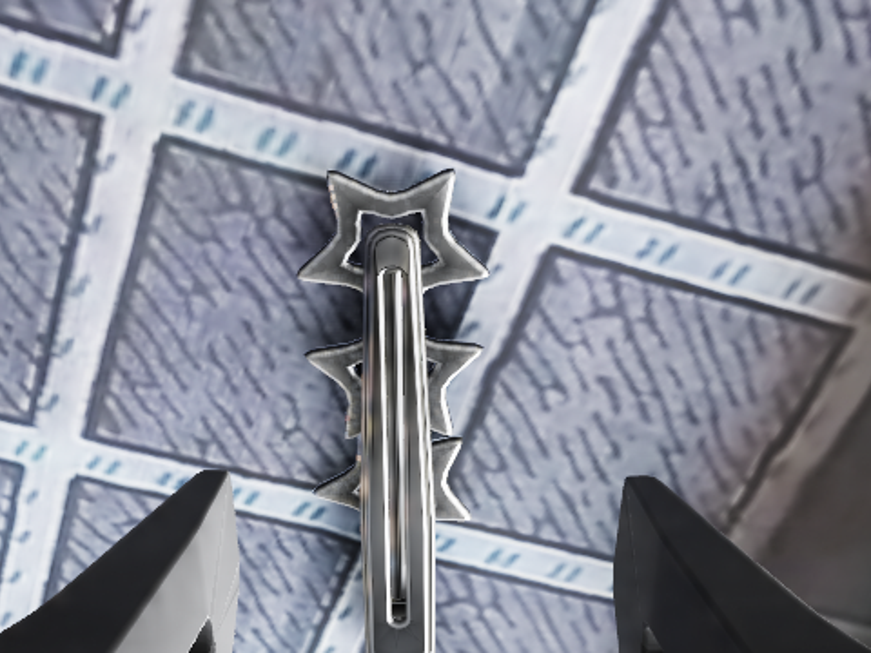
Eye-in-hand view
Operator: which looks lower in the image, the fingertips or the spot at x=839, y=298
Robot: the fingertips
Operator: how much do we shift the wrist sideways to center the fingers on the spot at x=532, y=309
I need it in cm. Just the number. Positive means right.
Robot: 1.1
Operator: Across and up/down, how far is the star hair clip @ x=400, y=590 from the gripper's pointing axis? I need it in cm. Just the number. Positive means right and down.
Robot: [-0.3, 1.9]
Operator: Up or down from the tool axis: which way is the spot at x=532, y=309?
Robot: up
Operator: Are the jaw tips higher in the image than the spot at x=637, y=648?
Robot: yes
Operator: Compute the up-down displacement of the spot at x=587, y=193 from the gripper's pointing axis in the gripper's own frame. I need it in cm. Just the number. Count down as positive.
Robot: -2.9
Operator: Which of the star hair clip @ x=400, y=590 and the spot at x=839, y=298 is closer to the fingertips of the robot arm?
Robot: star hair clip @ x=400, y=590
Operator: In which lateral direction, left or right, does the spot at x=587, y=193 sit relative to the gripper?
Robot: right
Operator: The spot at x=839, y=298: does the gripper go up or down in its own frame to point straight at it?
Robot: up
